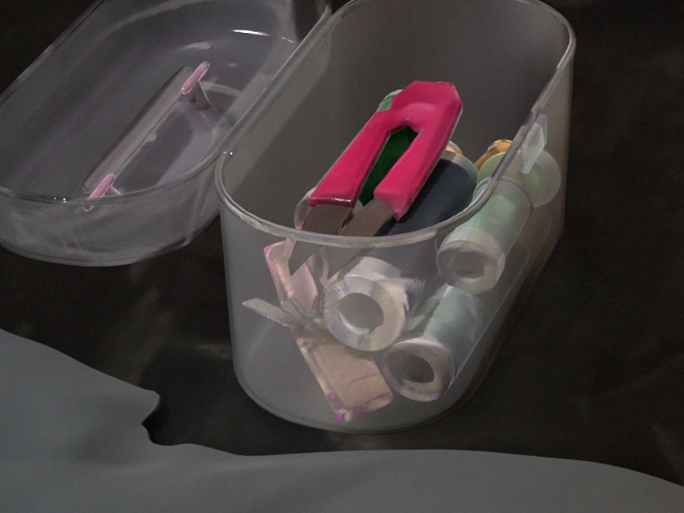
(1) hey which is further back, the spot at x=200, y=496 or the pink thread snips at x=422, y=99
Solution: Out of the spot at x=200, y=496 and the pink thread snips at x=422, y=99, the one further from the camera is the pink thread snips at x=422, y=99.
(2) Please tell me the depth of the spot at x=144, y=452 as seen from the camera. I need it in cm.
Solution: The depth of the spot at x=144, y=452 is 52.0 centimeters.
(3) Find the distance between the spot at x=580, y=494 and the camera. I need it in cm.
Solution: From the viewpoint of this photo, the spot at x=580, y=494 is 49.3 centimeters away.
